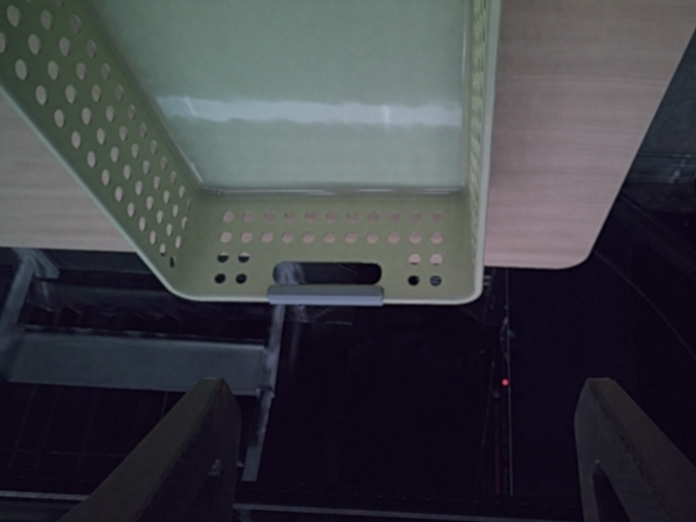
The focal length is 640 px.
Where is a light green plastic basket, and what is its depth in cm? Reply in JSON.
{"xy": [309, 120], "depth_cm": 39.0}
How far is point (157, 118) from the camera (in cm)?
39.2
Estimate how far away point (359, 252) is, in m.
0.439
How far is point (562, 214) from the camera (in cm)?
47.1
